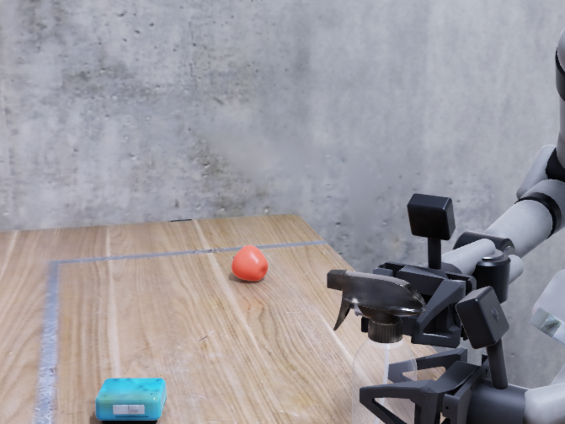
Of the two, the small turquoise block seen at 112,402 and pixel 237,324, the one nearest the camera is the small turquoise block seen at 112,402.
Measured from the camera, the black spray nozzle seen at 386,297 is 70.3 centimeters away.
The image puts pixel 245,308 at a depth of 113.1 centimeters.
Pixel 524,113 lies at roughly 173.6 centimeters from the camera.
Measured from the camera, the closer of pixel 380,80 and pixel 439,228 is pixel 439,228.
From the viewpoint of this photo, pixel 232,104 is 158.6 centimeters away.
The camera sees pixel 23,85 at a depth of 148.9 centimeters.
